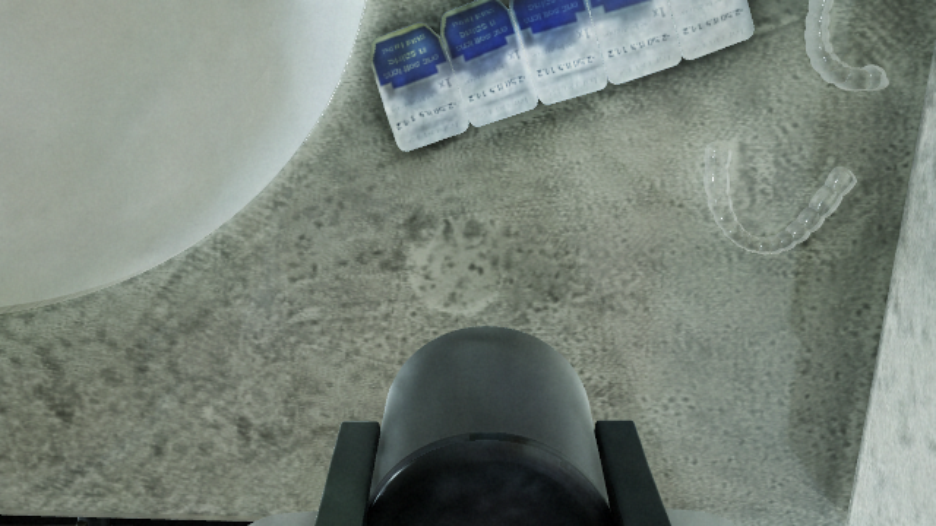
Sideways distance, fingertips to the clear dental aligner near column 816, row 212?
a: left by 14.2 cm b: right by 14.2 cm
b: right by 14.2 cm
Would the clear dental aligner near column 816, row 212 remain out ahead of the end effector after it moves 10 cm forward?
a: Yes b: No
a: Yes
